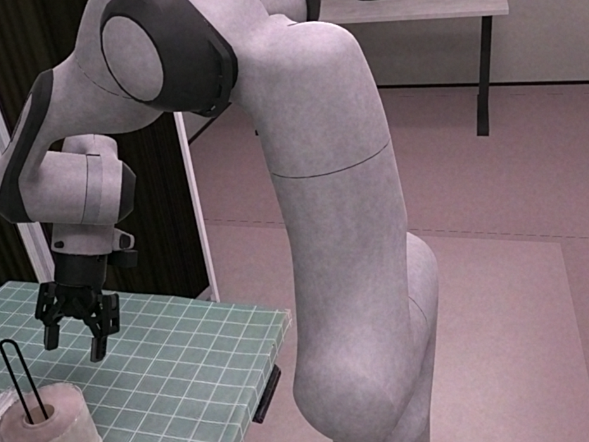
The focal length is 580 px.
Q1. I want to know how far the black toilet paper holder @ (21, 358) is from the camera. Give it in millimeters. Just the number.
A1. 815

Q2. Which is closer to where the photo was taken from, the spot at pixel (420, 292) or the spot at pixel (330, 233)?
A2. spot at pixel (330, 233)

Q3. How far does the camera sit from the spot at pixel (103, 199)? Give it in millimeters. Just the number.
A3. 772

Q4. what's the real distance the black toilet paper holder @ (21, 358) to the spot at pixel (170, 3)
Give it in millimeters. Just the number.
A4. 600

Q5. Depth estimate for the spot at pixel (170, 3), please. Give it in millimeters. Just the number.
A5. 420

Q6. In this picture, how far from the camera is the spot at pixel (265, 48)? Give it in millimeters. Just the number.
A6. 449

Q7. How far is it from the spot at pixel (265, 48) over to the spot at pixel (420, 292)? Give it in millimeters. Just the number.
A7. 282

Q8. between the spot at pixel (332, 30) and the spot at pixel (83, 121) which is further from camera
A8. spot at pixel (83, 121)

